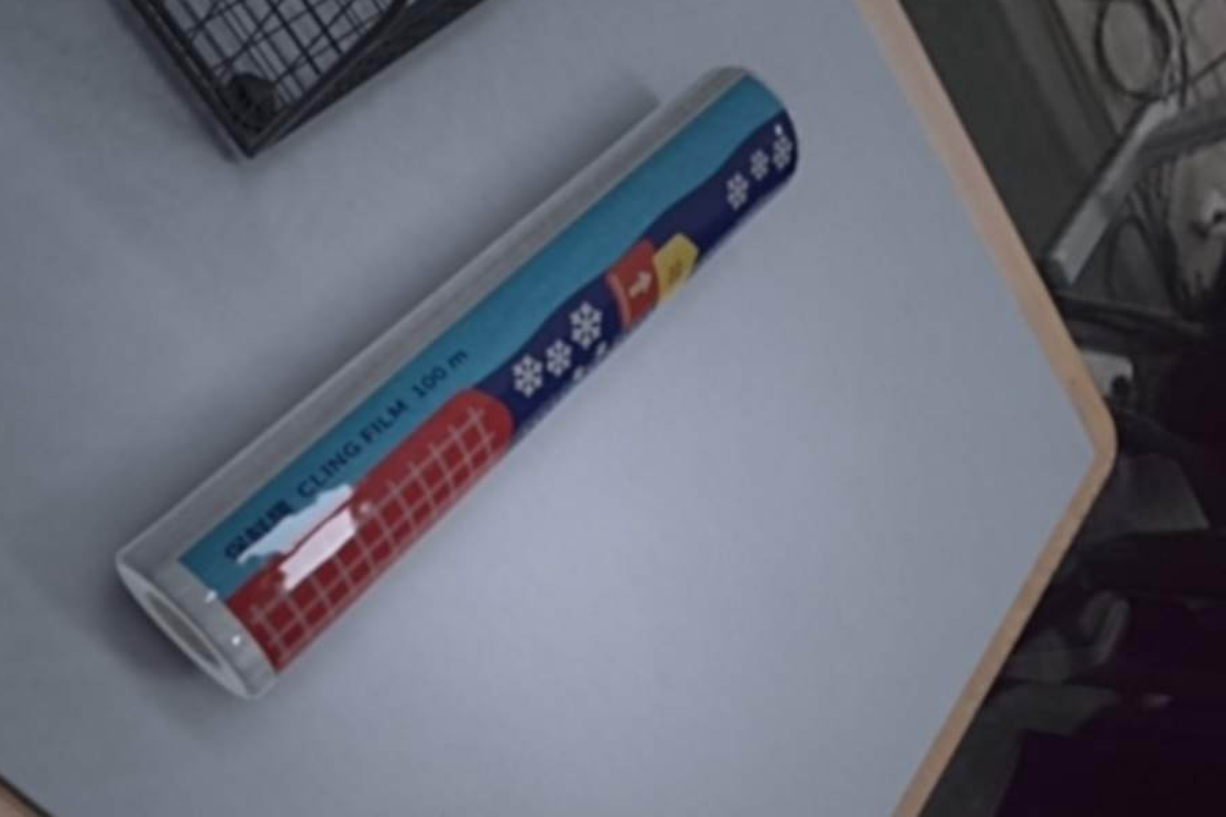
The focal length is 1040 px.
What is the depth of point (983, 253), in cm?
56.3
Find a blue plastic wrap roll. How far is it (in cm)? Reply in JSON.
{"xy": [710, 169], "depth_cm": 37.9}
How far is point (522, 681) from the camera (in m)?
0.399
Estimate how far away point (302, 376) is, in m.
0.354
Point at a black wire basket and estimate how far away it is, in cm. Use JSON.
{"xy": [409, 33], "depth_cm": 32.0}
